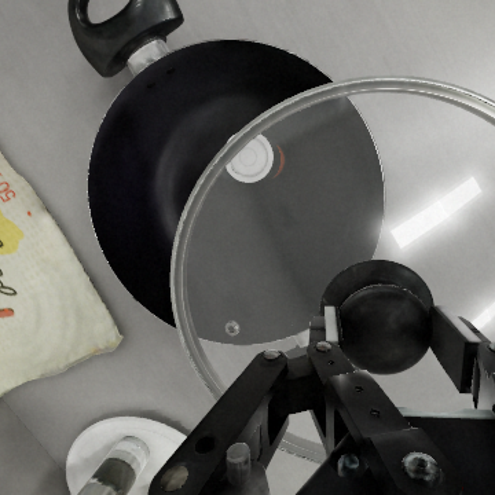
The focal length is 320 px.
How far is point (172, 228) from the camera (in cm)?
37.3
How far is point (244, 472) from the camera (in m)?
0.072
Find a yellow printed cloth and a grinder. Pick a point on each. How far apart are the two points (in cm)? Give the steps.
Yellow printed cloth: at (41, 319), depth ≈ 42.0 cm
Grinder: at (120, 472), depth ≈ 40.1 cm
Offset in the image plane ≈ 21.6 cm
Depth offset = 42.0 - 40.1 = 1.9 cm
Total distance = √(offset in the image plane² + depth offset²) = √(21.6² + 1.9²) = 21.7 cm
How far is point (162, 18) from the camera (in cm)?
23.7
